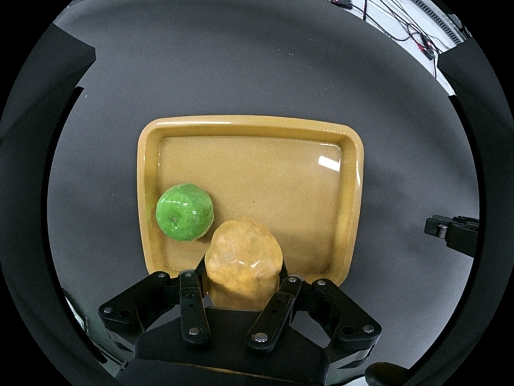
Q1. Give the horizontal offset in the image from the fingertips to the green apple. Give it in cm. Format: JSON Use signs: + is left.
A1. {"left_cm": 8.3}

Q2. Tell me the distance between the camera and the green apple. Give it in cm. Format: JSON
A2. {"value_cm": 19.5}

